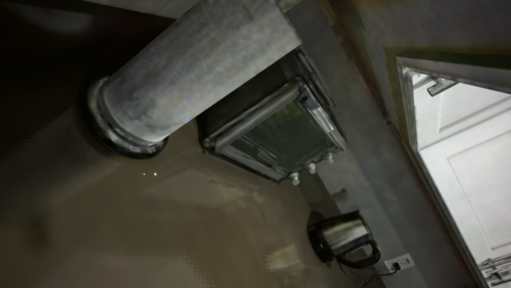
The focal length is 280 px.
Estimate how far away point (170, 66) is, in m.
0.38
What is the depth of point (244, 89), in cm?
65.3
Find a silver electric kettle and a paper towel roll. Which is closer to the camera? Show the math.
Silver electric kettle: pixel (339, 230), depth ~ 98.4 cm
Paper towel roll: pixel (186, 61), depth ~ 37.3 cm
Compare the depths: 37.3 < 98.4
Closer to the camera: paper towel roll
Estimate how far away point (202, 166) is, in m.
0.63
